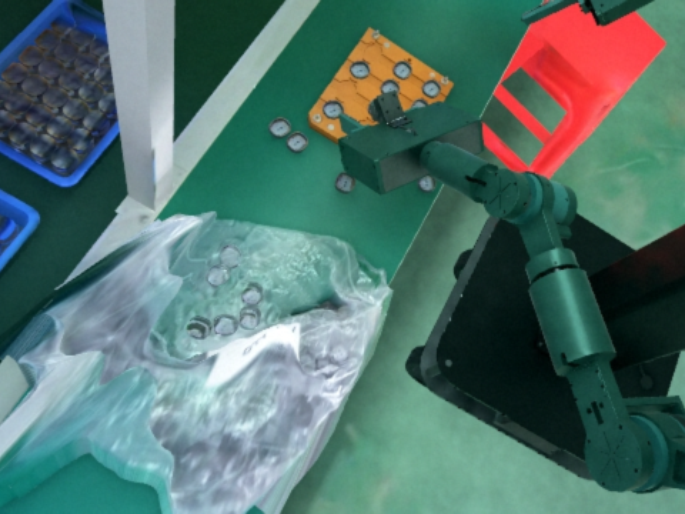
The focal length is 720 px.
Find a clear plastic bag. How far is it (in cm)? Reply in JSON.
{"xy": [216, 390], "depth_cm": 80.6}
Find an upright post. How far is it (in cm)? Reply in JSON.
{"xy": [144, 26], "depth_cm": 53.6}
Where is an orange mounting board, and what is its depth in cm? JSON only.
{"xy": [347, 93], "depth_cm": 101.6}
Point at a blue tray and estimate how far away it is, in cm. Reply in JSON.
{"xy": [97, 22], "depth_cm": 94.2}
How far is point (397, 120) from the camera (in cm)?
87.1
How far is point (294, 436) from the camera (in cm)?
81.7
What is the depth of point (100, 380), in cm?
76.7
